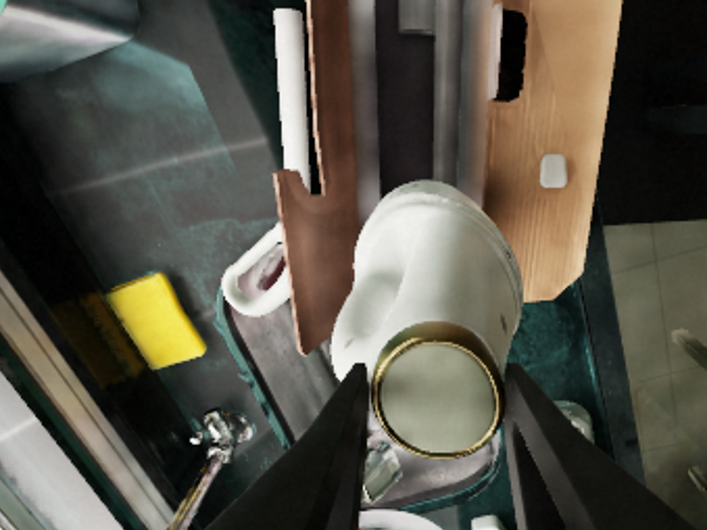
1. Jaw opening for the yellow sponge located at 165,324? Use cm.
About 7.3 centimeters across.
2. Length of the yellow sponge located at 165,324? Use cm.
Best guess, 11.0 centimeters.
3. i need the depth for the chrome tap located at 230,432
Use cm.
Somewhere near 60.0 centimeters.
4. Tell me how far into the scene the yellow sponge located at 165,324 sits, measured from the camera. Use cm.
About 54.5 centimeters from the camera.
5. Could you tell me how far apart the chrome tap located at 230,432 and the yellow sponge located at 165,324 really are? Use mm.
Somewhere around 167 millimeters.
